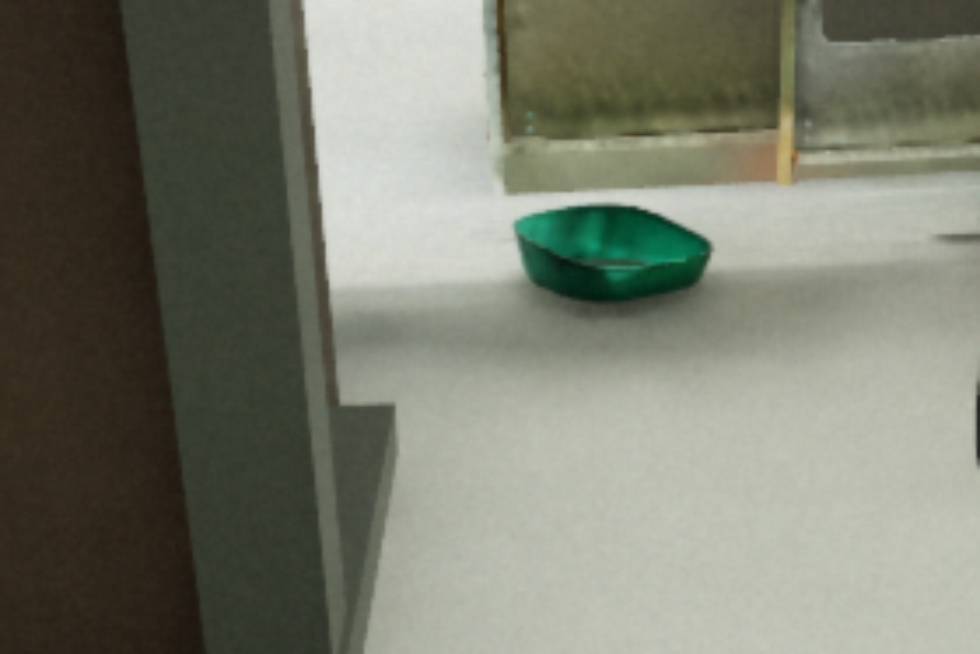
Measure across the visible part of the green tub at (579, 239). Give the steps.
Physical span ≈ 15.3 cm
Opposite edges: (518, 253), (710, 253)
Apparent span = 710 - 518 = 192 px
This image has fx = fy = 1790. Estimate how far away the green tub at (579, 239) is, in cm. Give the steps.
Distance from the camera = focal length × physical span / apparent span = 1790 × 15.3 / 192 = 142.6 cm
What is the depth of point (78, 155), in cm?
80.7
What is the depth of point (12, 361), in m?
0.849
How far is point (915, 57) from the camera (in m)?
1.653
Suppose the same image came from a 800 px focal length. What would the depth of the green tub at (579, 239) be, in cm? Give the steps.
Distance from the camera = focal length × physical span / apparent span = 800 × 15.3 / 192 = 63.8 cm
